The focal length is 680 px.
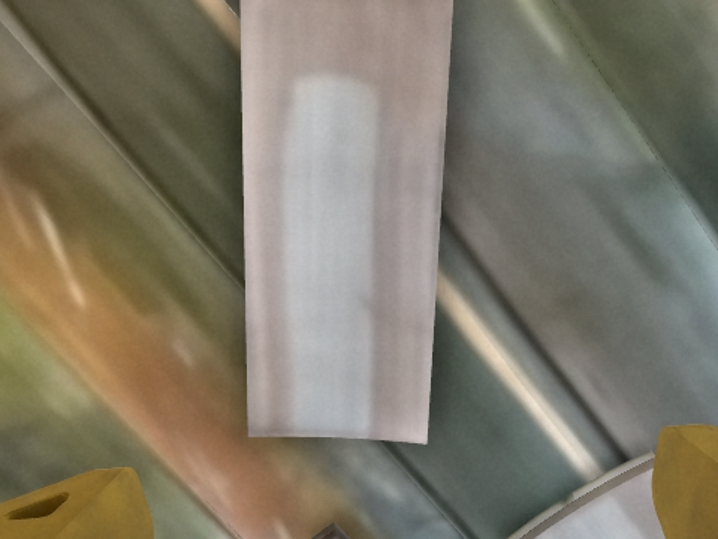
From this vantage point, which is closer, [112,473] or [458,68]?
[112,473]

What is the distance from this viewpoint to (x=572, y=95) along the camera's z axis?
0.15 meters

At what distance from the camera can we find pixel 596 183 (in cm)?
15.7

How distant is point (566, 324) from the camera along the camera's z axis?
165 mm

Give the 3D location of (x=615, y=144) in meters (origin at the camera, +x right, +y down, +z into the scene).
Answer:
(0.059, -0.029, 0.155)

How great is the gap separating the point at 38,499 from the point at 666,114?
14.3cm

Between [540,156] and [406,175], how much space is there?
32mm

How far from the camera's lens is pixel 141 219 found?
0.541ft

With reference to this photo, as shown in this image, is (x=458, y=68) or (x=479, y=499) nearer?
(x=458, y=68)

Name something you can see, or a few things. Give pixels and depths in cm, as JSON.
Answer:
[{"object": "bamboo scrap", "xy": [358, 101], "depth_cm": 14.7}]

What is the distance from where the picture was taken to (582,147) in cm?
15.5

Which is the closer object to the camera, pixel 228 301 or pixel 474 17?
pixel 474 17

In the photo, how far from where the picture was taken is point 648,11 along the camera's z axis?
0.15 meters

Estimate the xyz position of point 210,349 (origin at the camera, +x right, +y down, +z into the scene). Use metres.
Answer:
(-0.036, 0.020, 0.170)

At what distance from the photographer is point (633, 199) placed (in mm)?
158

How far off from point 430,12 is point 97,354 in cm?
11.0

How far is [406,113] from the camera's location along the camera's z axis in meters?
0.15

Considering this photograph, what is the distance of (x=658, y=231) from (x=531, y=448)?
2.51 inches
